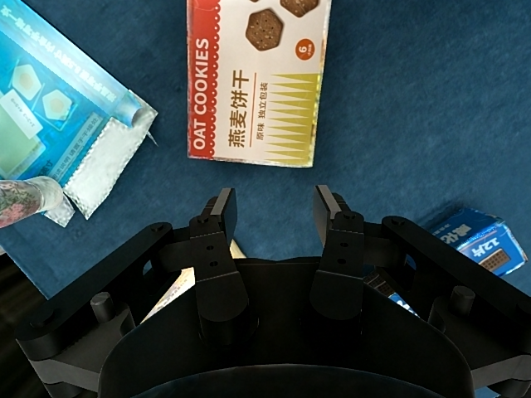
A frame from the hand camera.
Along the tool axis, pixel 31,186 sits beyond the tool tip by 70 millimeters.
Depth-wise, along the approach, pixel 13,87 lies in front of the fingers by 115 millimeters.
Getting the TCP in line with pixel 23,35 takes 218 millimeters left and 103 millimeters up.
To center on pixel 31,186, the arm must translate left.
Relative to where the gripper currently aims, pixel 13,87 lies 237 millimeters left and 62 millimeters up.
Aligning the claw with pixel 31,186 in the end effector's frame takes 212 millimeters left and 18 millimeters down.
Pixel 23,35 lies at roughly 229 millimeters from the camera.
